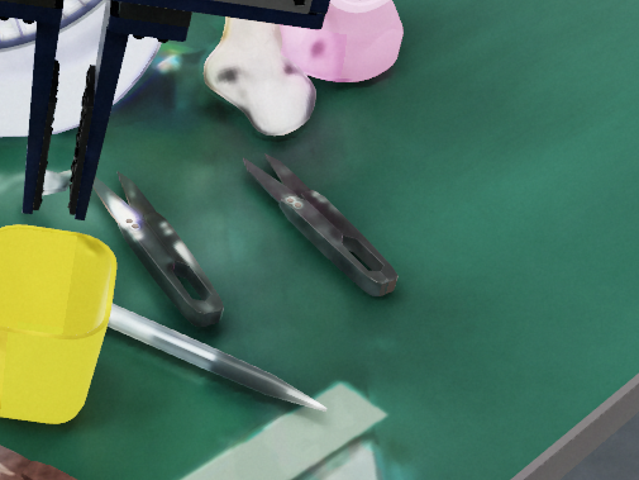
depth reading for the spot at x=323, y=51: 0.888 m.
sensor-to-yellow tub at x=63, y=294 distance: 0.700 m.
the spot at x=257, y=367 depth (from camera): 0.715 m.
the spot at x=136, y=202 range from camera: 0.788 m.
